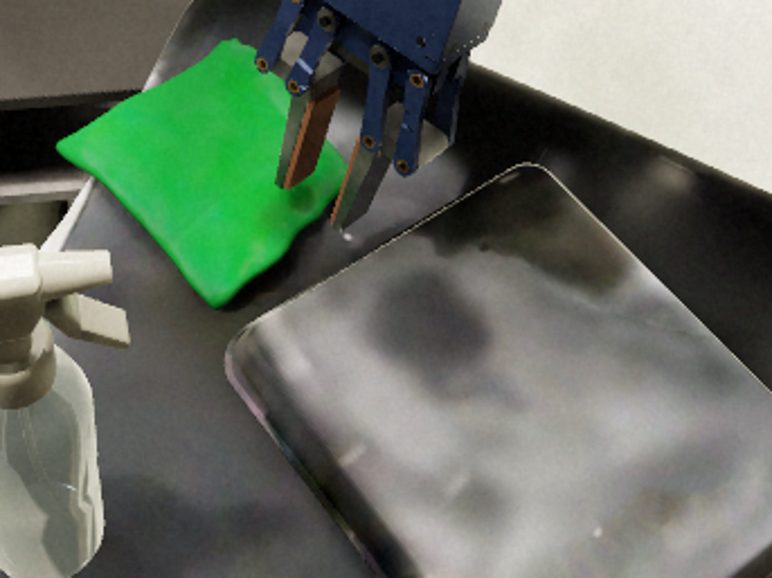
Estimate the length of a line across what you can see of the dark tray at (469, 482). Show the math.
Physical span ≈ 18.5 cm
Opposite edges: (368, 564), (693, 314)
Span in the image = sqrt((693 - 368)^2 + (564 - 314)^2) = 410 px
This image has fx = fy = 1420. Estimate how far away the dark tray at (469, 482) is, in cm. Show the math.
Distance = focal length * physical span / span in the image = 1420 * 18.5 / 410 = 64.1 cm
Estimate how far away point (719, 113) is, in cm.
133.7
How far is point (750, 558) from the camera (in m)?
0.57
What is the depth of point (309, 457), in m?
0.60
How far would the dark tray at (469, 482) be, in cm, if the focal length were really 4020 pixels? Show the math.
Distance = focal length * physical span / span in the image = 4020 * 18.5 / 410 = 181.4 cm
